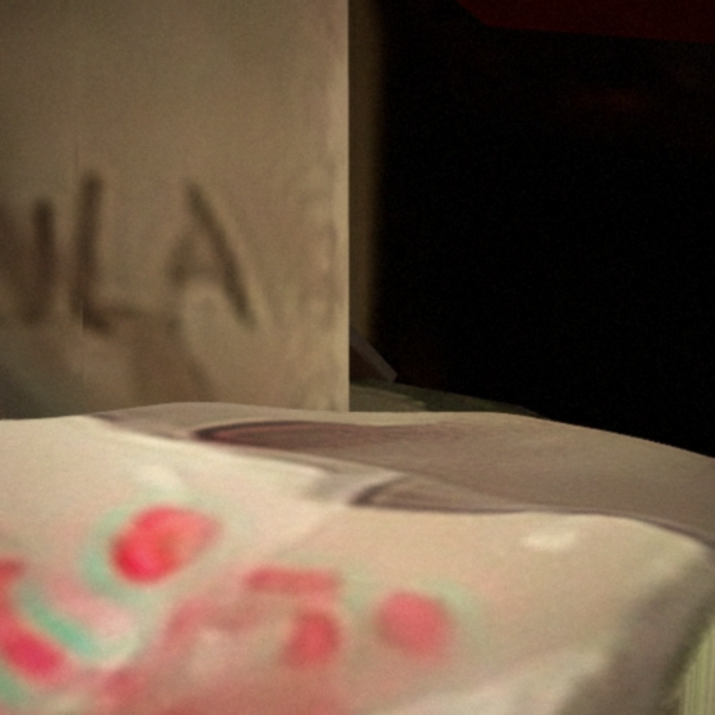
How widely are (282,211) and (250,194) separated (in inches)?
0.43

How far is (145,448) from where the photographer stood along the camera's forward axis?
0.34 m

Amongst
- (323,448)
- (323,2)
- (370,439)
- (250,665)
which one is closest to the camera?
(250,665)

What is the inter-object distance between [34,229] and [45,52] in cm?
3.7

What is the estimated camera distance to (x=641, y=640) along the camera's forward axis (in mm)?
297

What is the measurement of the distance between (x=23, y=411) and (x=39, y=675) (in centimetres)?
19.6

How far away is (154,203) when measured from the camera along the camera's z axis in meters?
0.47

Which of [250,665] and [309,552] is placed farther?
[309,552]

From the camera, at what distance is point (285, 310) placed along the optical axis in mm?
494

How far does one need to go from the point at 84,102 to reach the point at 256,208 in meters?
0.04

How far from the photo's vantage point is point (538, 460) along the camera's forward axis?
386 mm

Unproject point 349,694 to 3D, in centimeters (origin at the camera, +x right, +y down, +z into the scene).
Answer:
(-0.1, 4.1, 27.6)

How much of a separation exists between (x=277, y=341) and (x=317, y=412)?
8.0 centimetres

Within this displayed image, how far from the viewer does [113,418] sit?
14.19 inches

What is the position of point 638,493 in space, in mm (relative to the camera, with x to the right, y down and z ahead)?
(45, 22, 364)

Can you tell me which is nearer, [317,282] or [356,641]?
[356,641]

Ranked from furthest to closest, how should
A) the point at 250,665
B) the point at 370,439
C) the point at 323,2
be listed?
the point at 323,2 → the point at 370,439 → the point at 250,665

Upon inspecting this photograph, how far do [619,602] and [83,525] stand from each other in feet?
0.24

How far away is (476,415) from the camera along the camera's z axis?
1.454 ft

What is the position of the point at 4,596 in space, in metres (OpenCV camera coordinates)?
(-0.047, 0.032, 0.298)

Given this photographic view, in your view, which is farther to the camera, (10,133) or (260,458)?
(10,133)

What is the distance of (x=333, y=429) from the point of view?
394 mm

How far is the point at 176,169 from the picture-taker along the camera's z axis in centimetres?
47.0
